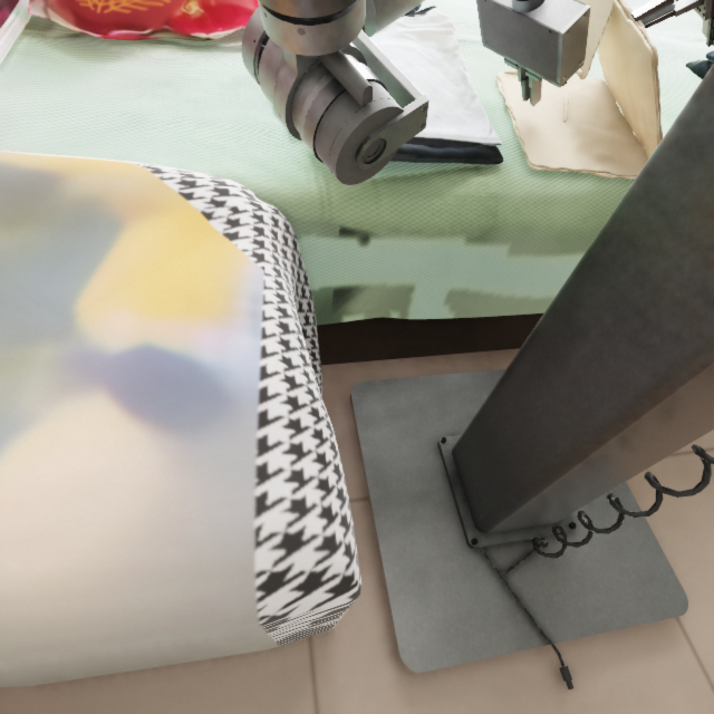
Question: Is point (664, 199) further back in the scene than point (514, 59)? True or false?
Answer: false

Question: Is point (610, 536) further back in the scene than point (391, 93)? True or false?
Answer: true

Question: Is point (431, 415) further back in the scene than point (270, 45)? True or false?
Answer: true

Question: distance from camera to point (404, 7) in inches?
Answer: 15.4in

